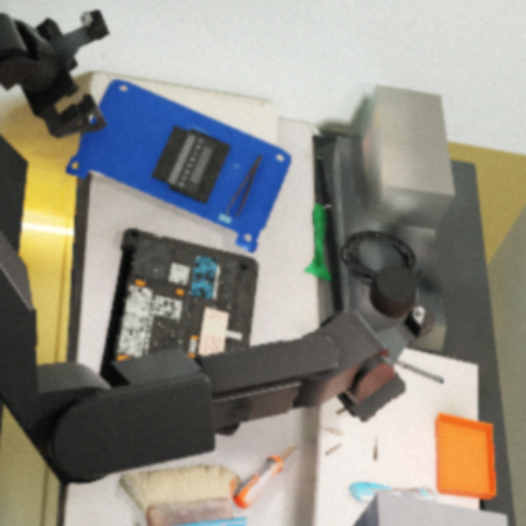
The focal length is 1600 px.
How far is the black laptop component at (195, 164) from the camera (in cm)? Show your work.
Actual size ~ 8.1 cm
Edge pixels: (162, 150), (219, 175)
Size in the image = sqrt((219 - 162)**2 + (175 - 150)**2) = 62 px
Depth = focal length * actual size / size in the image = 1600 * 8.1 / 62 = 209.0 cm
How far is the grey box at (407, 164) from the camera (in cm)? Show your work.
Actual size ~ 19.1 cm
Edge pixels: (400, 87), (414, 226)
Size in the image = sqrt((414 - 400)**2 + (226 - 87)**2) = 140 px
Depth = focal length * actual size / size in the image = 1600 * 19.1 / 140 = 218.3 cm
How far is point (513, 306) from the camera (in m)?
2.407
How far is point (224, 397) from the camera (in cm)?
161.4
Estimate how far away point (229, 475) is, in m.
1.865
